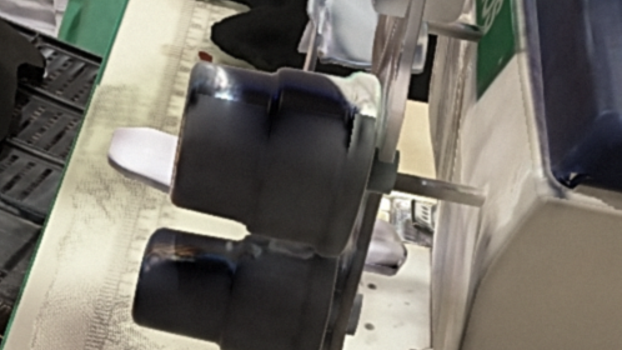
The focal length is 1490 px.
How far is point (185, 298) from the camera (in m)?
0.27
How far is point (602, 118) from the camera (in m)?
0.27
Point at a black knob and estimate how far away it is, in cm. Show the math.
Pixel: (264, 286)
Edge pixels: (142, 261), (334, 320)
Span in the image = sqrt((334 - 142)**2 + (320 - 261)**2) = 201 px
Actual span ~ 3.7 cm
Depth = focal length * actual span / span in the image = 1490 * 3.7 / 201 = 27.4 cm
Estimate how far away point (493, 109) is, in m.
0.31
